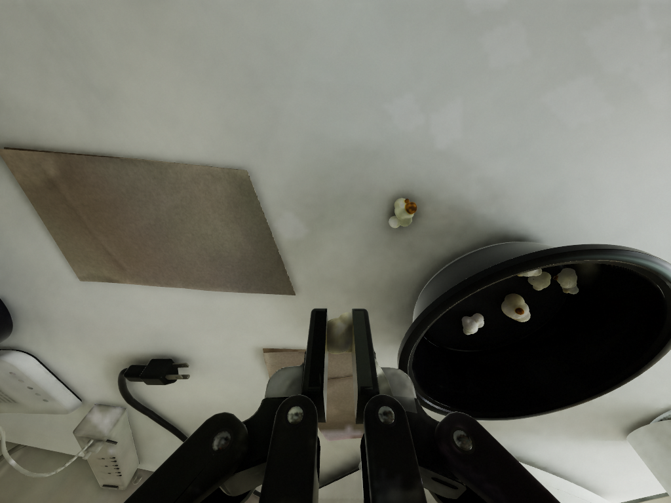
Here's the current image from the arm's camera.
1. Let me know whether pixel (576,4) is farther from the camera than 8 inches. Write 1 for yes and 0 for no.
0
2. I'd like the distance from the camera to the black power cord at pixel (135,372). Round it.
10 inches
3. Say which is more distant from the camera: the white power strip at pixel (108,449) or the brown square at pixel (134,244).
the white power strip
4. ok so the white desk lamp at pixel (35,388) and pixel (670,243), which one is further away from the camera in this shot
the white desk lamp at pixel (35,388)
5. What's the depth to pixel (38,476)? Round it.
10 inches
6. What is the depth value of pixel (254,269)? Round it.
8 inches
